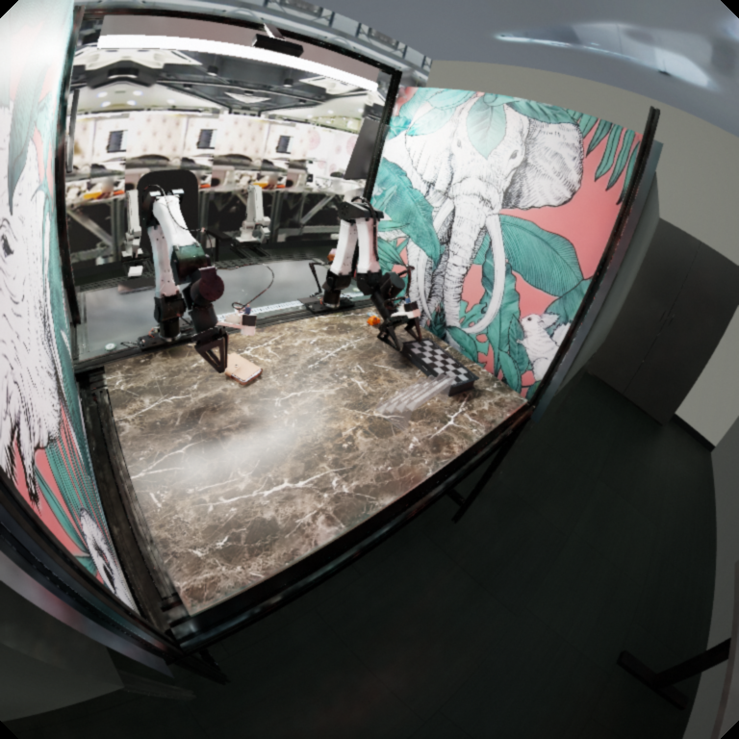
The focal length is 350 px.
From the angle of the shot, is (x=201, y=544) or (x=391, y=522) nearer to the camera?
(x=201, y=544)

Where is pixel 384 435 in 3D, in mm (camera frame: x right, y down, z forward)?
(35, 156, 822)

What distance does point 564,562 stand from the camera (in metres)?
1.385

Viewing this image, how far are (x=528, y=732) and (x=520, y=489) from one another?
1.288 meters

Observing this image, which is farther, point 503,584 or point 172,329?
point 503,584

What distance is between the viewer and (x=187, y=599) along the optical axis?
41.0 centimetres

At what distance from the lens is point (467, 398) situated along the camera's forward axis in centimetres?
102.0

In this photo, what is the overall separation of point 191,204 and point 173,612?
2410 millimetres

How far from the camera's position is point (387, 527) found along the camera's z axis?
636 mm

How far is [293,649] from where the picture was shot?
91.3 centimetres

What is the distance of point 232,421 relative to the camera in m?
0.744

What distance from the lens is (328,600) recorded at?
1102 millimetres

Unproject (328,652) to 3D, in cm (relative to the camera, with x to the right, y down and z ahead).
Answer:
(-14.1, 97.8, 93.1)

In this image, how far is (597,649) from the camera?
38.45 inches

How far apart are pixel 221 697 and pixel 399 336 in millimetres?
1414

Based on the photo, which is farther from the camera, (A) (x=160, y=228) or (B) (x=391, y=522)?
(A) (x=160, y=228)

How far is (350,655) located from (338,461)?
827 millimetres

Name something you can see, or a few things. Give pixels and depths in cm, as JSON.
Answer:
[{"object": "clear plastic rack", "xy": [390, 409], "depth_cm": 85.2}, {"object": "card holder", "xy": [248, 369], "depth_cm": 87.7}]
